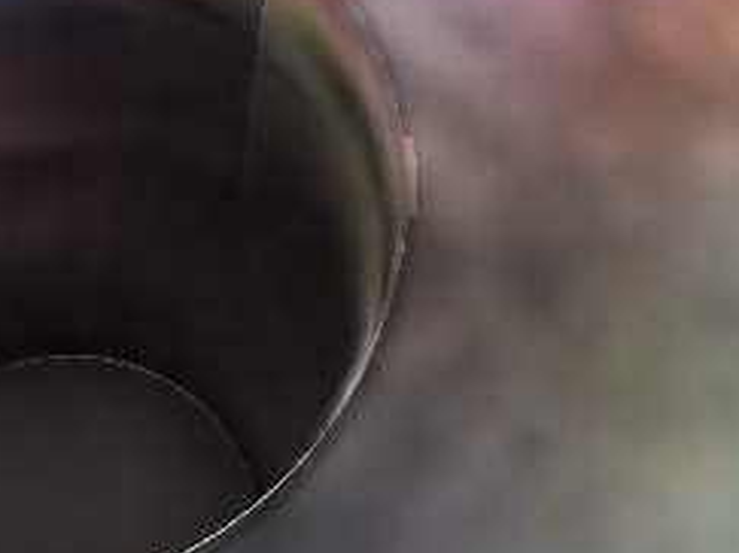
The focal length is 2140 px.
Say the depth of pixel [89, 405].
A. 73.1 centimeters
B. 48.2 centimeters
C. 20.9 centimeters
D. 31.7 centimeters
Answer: C
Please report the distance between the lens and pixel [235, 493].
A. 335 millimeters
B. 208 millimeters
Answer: B
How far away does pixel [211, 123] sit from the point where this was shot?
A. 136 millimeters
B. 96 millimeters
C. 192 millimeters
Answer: A
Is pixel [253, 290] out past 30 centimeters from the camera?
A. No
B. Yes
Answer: A
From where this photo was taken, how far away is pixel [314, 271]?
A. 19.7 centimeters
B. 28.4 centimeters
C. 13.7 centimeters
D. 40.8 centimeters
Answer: C
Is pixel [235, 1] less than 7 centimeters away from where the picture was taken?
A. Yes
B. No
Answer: B
